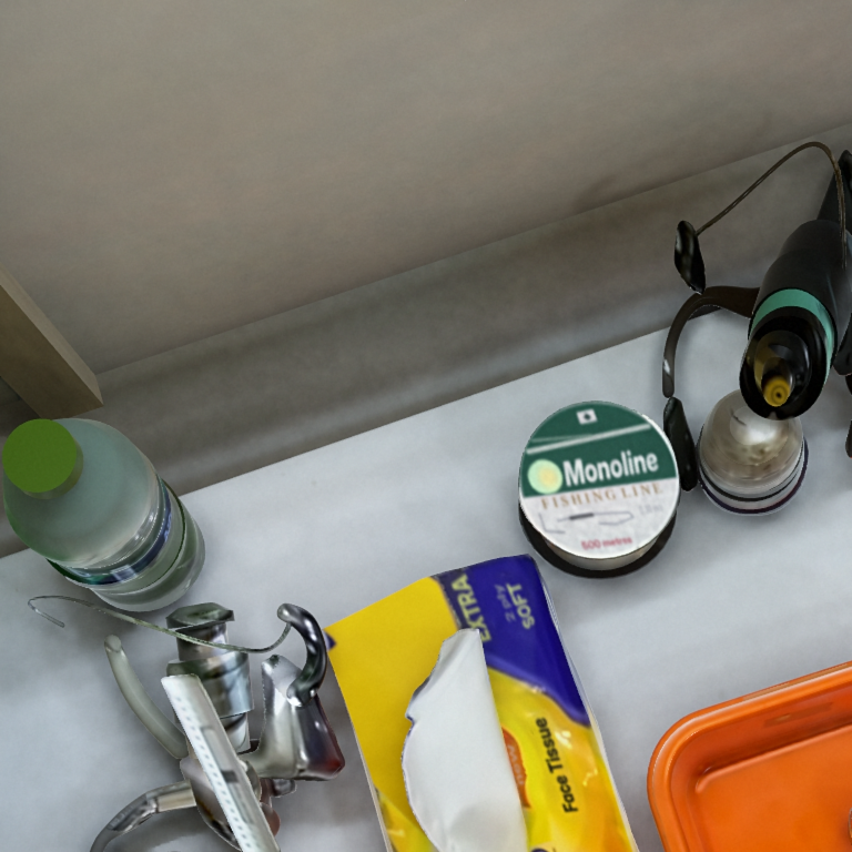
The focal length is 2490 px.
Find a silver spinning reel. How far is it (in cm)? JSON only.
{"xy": [216, 678], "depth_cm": 115.1}
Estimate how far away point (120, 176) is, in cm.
102.6
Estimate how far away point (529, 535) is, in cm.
121.6
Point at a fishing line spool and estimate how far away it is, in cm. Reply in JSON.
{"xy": [628, 475], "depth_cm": 115.6}
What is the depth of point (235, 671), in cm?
115.6
